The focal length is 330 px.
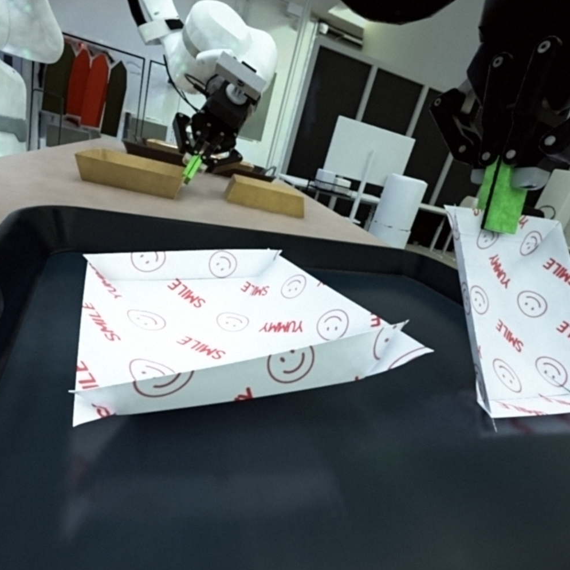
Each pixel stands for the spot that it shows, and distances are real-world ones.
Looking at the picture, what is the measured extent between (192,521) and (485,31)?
305mm

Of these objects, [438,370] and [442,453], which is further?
[438,370]

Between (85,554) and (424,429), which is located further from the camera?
(424,429)

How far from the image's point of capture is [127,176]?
435 millimetres

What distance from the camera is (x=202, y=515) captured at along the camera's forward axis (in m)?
0.102

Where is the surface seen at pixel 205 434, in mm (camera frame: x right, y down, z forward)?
(-29, 54, 126)

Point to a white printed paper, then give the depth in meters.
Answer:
(538, 298), 0.244 meters

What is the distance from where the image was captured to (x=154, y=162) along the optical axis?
1.783 ft

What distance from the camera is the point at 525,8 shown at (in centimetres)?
18.5

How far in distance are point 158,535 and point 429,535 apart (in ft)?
0.277

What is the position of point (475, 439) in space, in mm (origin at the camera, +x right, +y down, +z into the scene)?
(88, 70, 168)

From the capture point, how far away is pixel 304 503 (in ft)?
0.375

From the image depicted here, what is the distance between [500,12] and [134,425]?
0.943 ft

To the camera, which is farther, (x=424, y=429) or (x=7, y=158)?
(x=7, y=158)

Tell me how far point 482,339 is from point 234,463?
0.177 meters

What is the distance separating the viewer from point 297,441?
0.446 feet

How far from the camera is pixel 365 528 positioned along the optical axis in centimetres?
11.3

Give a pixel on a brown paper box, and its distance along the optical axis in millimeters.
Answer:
(120, 169), 428 millimeters

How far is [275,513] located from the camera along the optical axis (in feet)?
0.358
